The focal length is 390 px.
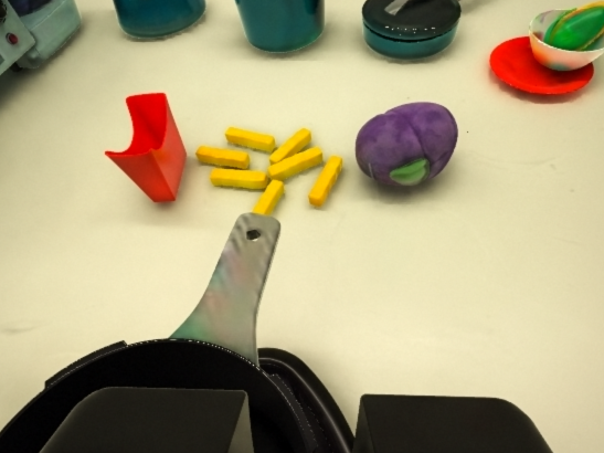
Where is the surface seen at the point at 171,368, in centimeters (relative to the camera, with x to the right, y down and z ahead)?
(-5.7, 6.2, 17.5)

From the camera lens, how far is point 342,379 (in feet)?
0.839

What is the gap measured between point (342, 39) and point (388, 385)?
40.8 cm

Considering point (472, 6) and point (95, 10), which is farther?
point (95, 10)

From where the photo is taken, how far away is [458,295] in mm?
278

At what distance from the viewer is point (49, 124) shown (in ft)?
1.478

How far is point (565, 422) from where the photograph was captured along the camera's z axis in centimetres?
22.6

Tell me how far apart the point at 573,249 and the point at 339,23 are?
387 millimetres

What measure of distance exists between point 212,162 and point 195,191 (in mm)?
35

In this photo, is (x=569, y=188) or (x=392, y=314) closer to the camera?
(x=392, y=314)

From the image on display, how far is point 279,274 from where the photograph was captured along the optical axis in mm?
305

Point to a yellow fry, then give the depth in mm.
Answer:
[290,162], 355 mm

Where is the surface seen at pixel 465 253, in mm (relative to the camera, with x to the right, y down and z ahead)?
(125, 21, 296)

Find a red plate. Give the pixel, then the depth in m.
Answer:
(533, 74), 0.399 m

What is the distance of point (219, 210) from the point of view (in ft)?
1.145

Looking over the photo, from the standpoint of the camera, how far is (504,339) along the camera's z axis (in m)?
0.257

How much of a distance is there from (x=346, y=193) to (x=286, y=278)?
0.095 m

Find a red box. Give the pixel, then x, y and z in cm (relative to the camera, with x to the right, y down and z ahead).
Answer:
(161, 138), at (-13.4, -8.4, 37.9)

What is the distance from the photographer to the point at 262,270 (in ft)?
0.595

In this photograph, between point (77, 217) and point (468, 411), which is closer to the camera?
point (468, 411)

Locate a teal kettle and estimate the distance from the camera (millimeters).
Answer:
(161, 4), 504 millimeters
